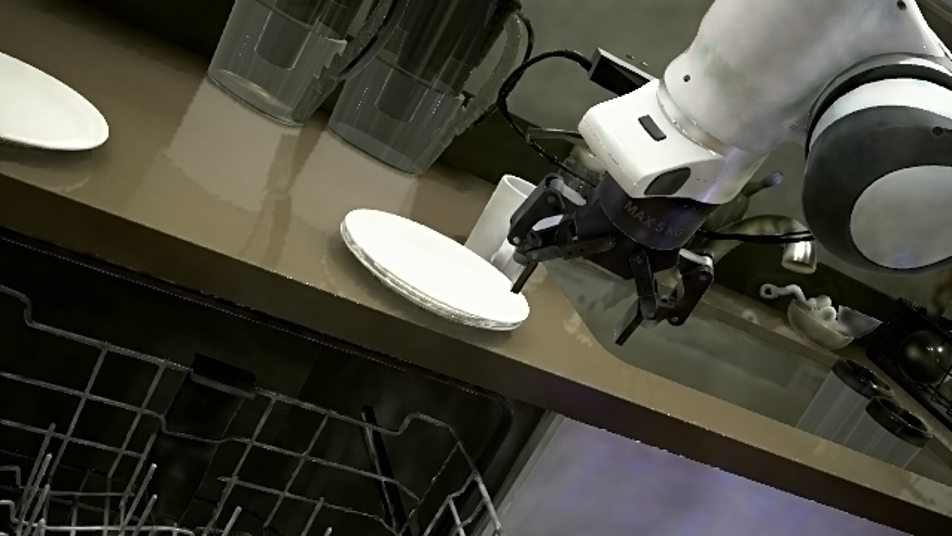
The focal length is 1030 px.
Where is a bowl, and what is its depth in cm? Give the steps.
Position in the image: (826, 337)
Opposite edges: (805, 337), (825, 295)
Apparent size = sqrt((825 - 805)^2 + (337 - 295)^2) = 47 px
True size: about 7.8 cm
Depth = focal length * true size / apparent size = 1030 * 7.8 / 47 = 170.9 cm
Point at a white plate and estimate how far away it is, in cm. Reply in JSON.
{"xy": [31, 101], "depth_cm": 90.8}
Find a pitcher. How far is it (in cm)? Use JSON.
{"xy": [290, 66], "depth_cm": 125.1}
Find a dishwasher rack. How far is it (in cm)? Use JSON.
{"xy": [194, 423], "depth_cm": 102.6}
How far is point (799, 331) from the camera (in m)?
1.737
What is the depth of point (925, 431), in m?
1.488
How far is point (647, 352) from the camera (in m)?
1.615
